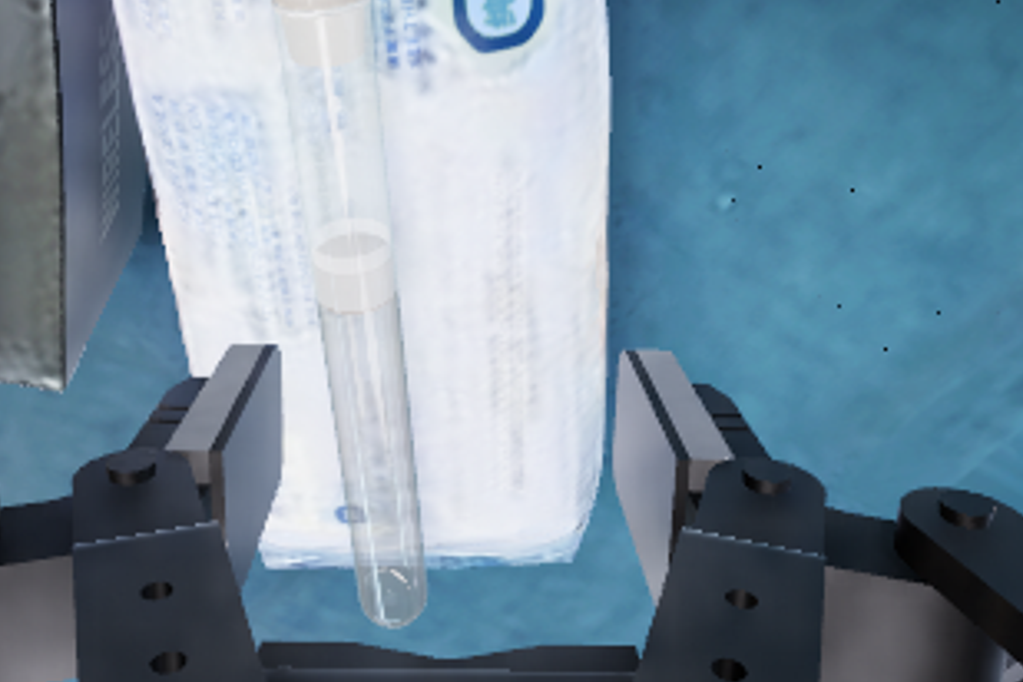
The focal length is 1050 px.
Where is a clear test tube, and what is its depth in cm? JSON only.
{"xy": [365, 398], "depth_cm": 25.6}
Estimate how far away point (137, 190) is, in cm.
30.4
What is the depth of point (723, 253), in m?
0.327
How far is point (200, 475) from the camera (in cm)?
11.8
